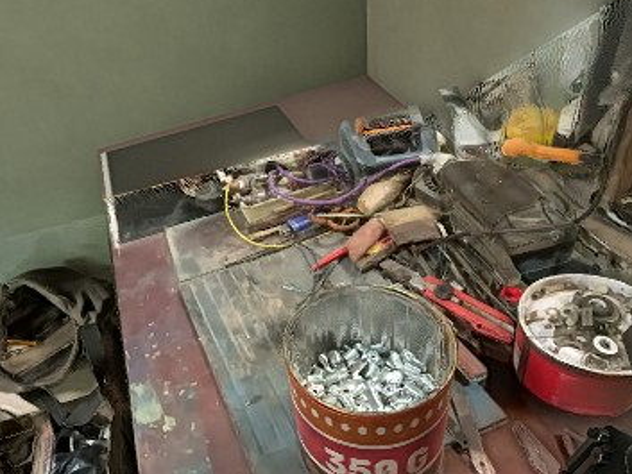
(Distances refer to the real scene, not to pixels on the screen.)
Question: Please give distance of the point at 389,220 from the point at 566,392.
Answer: I'd say 33.7 cm.

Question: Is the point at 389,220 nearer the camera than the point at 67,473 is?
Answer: yes

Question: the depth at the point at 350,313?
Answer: Roughly 54.7 cm.

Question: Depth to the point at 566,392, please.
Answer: Somewhere near 56.0 cm.

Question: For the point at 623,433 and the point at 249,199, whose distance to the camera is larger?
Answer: The point at 249,199 is the farther one.

